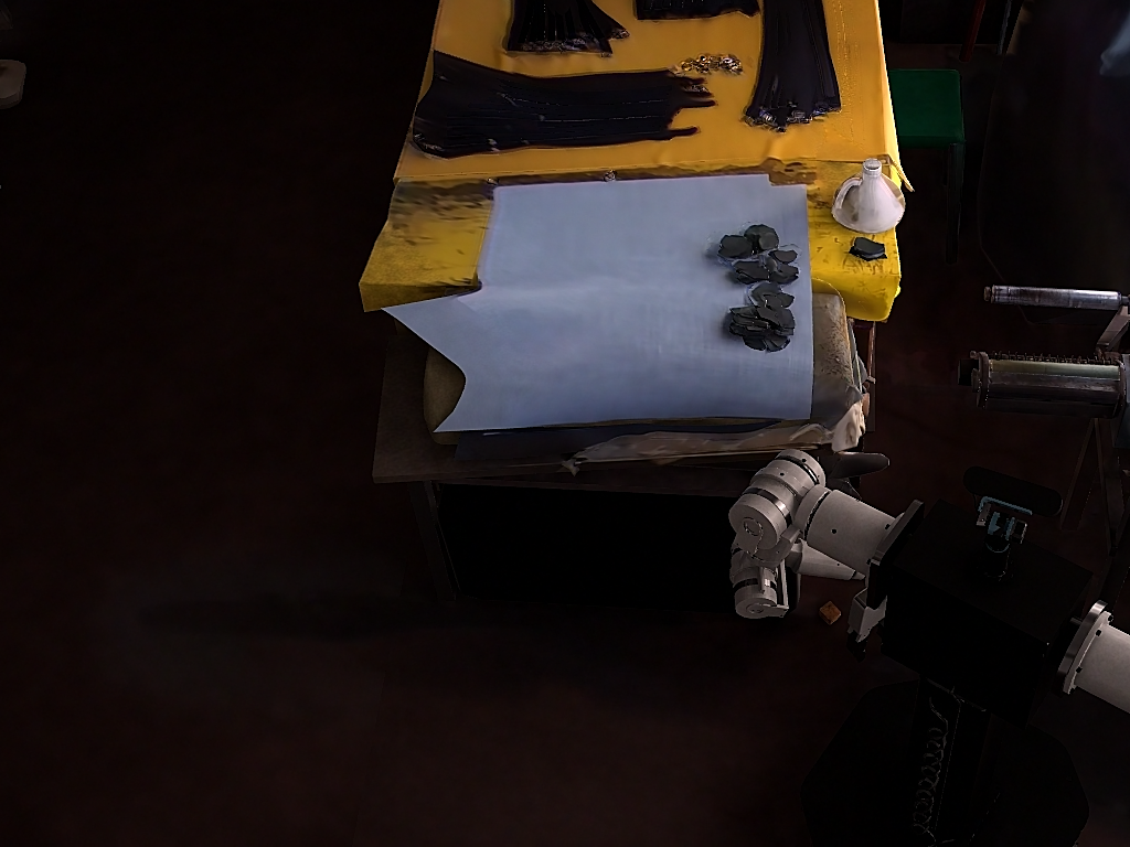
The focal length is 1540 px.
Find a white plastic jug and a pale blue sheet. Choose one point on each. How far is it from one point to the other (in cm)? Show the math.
White plastic jug: at (854, 202), depth ≈ 347.7 cm
Pale blue sheet: at (635, 323), depth ≈ 333.8 cm
Difference across the image ≈ 57.5 cm
Depth difference = 347.7 - 333.8 = 13.9 cm
Total distance = √(difference across the image² + depth difference²) = √(57.5² + 13.9²) = 59.2 cm
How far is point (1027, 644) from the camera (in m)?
2.496
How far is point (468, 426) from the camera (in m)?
3.336
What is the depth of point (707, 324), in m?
3.330
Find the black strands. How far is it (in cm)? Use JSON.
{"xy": [799, 47], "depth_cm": 392.7}
